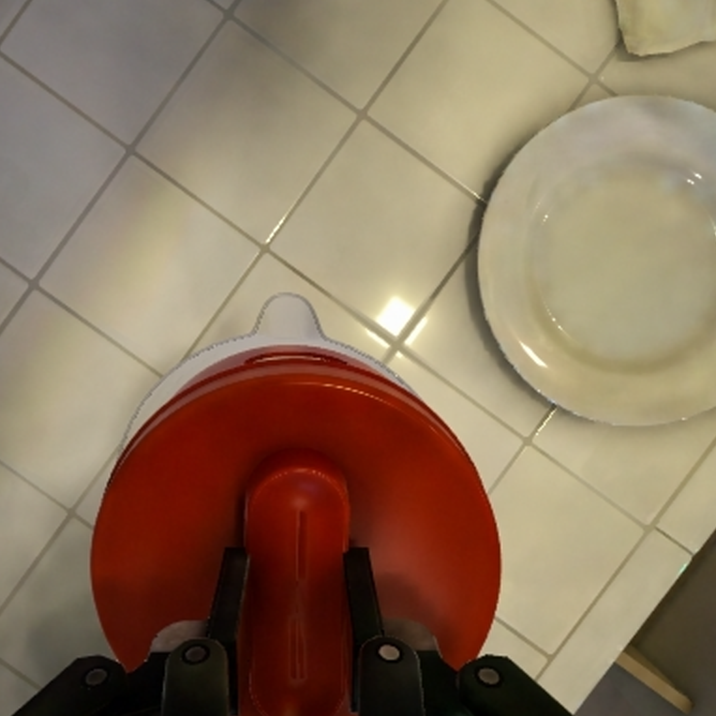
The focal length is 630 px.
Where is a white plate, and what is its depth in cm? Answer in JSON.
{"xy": [613, 312], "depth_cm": 41.9}
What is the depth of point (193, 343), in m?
0.426
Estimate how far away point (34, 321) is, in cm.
42.4
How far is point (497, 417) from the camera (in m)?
0.429
